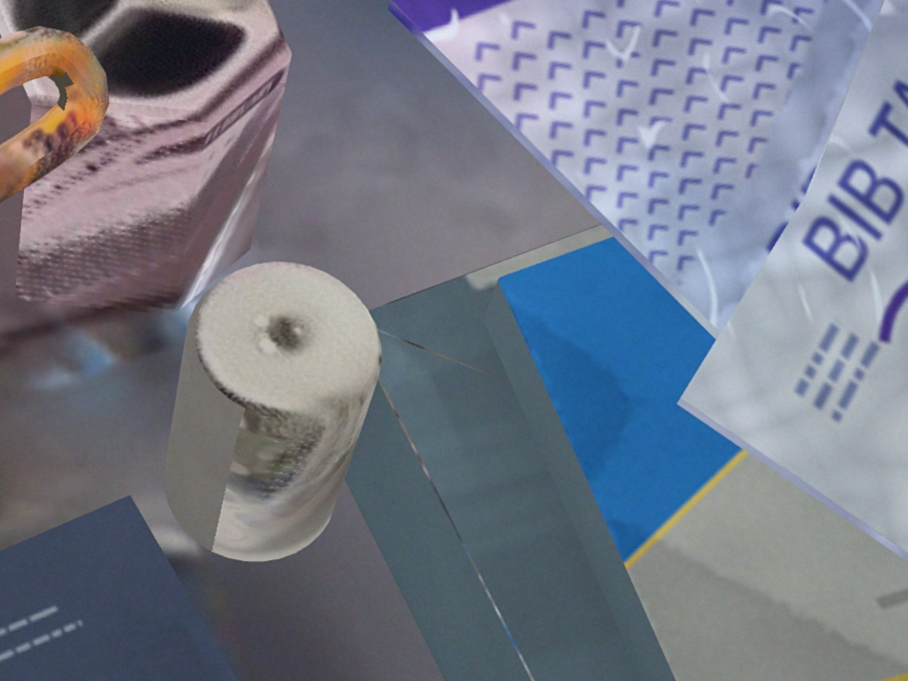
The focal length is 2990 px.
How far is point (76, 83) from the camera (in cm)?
70.8
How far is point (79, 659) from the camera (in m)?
0.80
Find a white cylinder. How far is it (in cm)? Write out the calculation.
Location: (251, 410)
Edge pixels: (176, 393), (360, 430)
Size in pixels = √((360 - 176)² + (430 - 393)²) = 188 px
Actual size ≈ 4.9 cm
Distance from the camera = focal length × actual size / size in pixels = 2990 × 4.9 / 188 = 77.9 cm
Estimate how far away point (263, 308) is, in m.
0.78
